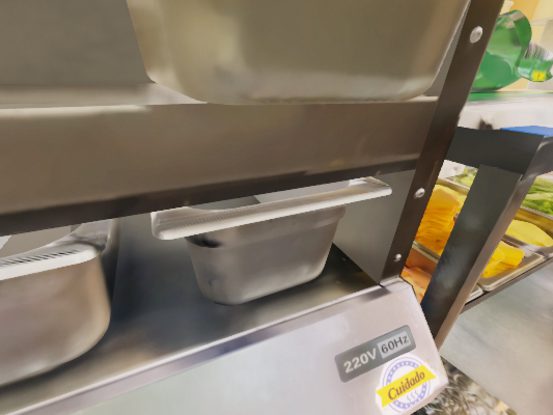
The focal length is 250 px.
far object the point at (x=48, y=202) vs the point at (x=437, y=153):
the point at (x=437, y=153)
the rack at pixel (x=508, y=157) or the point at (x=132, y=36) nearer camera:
the rack at pixel (x=508, y=157)
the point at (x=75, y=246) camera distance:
119 mm
